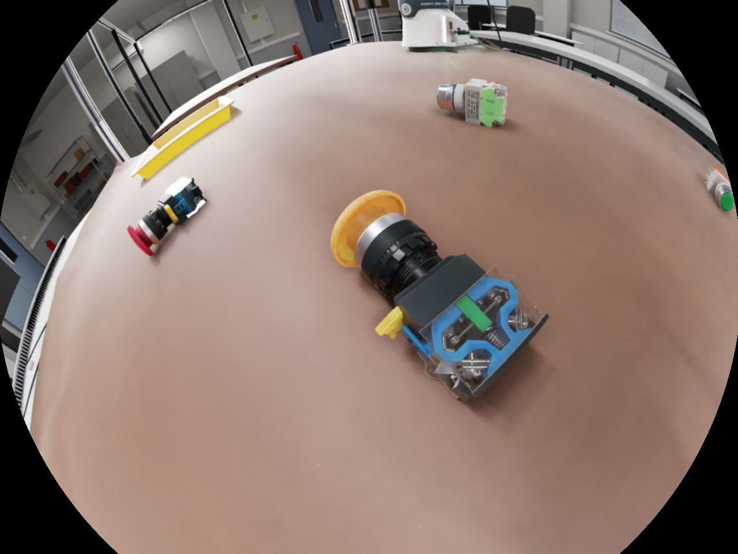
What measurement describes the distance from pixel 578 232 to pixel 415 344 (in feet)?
0.384

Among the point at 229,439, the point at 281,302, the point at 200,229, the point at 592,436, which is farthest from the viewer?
the point at 200,229

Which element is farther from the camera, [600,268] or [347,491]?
[600,268]

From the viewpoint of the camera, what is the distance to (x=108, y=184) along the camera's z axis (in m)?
0.501

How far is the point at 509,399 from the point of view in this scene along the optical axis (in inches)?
3.10

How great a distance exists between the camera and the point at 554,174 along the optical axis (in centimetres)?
13.8

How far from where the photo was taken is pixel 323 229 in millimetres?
146

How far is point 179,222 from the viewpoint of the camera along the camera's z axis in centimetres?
18.8

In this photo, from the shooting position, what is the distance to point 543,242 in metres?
0.112

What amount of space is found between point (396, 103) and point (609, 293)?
0.269 m

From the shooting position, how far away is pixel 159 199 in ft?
0.578

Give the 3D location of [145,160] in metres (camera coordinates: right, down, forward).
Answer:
(-0.525, -0.273, 0.398)

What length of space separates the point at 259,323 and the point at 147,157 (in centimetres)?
65.2

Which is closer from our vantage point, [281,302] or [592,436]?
[592,436]

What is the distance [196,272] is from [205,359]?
7.0 centimetres

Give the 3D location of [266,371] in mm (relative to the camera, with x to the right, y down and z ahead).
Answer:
(-46, 42, 104)

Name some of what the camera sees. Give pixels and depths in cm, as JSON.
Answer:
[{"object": "yellow tray", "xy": [168, 141], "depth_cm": 51.7}, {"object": "push button", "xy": [151, 228], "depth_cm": 16.6}]

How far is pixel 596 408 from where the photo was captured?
65mm
